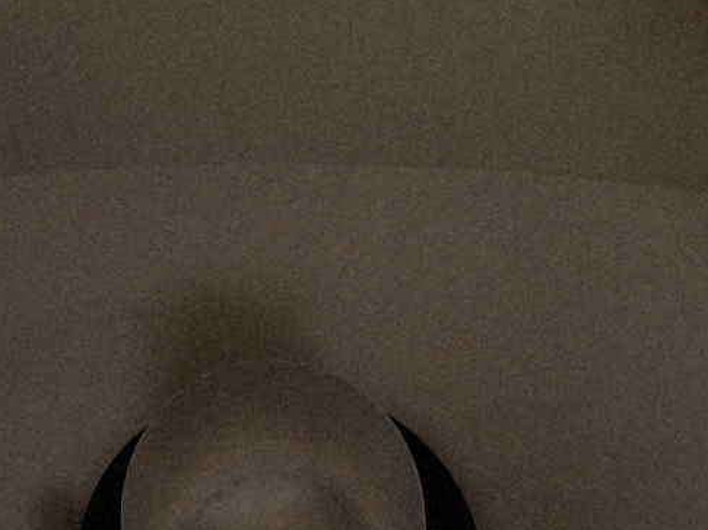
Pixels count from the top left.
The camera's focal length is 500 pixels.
What planar nudge makes the fingers point straight at the spot at (301,237)? Answer in inches.

left 0.7in / up 0.7in

Does the spot at (178,507) appear on the right-hand side relative to the gripper? Answer yes or no.

no

Checking: how far is the spot at (301,237) from my camera right now? Answer in inches.

approximately 8.2in

how far forward must the claw go to be level with the spot at (178,507)
Answer in inches.

approximately 0.2in

